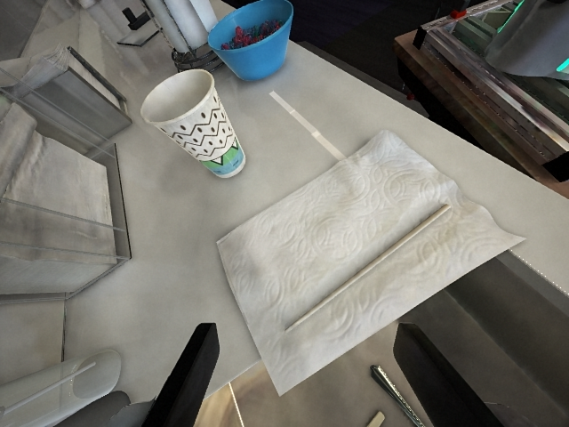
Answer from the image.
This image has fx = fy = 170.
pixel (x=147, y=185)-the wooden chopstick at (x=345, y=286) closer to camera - the wooden chopstick at (x=345, y=286)
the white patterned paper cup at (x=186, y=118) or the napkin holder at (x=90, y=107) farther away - the napkin holder
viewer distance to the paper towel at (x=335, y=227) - 20 centimeters
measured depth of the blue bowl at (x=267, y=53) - 31 centimeters
